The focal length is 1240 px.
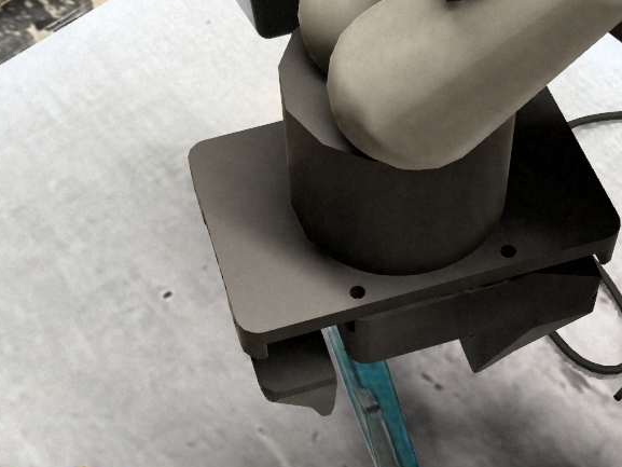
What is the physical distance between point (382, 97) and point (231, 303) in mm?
75

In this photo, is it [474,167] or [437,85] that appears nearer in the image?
[437,85]

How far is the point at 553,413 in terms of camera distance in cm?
46.1

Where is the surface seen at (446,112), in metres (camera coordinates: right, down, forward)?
(0.028, -0.025, 0.258)

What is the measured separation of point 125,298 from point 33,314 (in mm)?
36

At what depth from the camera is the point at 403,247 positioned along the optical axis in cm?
30.3

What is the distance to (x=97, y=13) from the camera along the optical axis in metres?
0.563

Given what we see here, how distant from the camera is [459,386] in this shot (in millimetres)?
469

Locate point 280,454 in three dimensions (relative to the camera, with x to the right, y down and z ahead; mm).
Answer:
(-11, 81, 456)

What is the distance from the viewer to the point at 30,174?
52.2 cm

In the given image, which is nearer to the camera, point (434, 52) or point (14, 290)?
point (434, 52)

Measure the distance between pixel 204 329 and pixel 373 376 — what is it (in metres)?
0.070

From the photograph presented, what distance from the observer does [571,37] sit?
237 millimetres

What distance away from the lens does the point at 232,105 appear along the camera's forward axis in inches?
21.32

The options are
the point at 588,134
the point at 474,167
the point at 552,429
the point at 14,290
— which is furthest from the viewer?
the point at 588,134

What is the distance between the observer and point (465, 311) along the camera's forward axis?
1.075 feet

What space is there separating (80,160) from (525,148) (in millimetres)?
246

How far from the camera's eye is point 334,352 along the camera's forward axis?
18.55 inches

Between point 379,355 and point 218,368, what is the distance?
0.159 metres

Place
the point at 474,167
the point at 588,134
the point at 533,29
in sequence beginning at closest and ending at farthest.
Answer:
the point at 533,29
the point at 474,167
the point at 588,134

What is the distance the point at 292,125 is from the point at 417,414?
202 mm

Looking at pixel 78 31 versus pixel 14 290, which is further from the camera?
pixel 78 31

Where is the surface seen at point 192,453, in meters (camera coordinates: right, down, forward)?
(-0.044, 0.081, 0.457)
